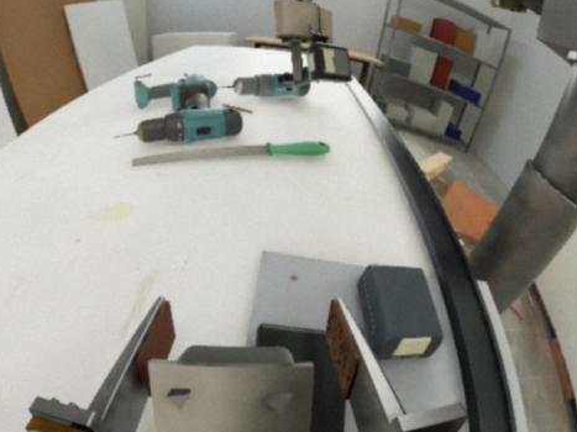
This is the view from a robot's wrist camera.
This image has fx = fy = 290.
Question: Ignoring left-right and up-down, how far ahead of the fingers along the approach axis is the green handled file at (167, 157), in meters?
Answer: Roughly 0.288 m.

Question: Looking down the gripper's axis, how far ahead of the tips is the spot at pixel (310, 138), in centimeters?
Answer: It's 40.8 cm.

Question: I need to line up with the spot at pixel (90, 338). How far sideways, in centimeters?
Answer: Approximately 13.4 cm to the left.

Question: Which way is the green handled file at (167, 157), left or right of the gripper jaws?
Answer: Hmm, left.

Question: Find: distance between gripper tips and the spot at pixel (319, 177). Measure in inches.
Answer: 11.9 in from the fingertips.

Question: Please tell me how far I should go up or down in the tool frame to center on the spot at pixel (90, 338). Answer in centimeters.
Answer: Shift 5.3 cm down.

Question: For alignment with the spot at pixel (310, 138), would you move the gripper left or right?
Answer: Pretty sure it's right.

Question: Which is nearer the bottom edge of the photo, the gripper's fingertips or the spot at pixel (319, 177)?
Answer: The gripper's fingertips are nearer the bottom of the photo than the spot at pixel (319, 177).

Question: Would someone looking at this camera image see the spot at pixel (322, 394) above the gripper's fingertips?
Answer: No.

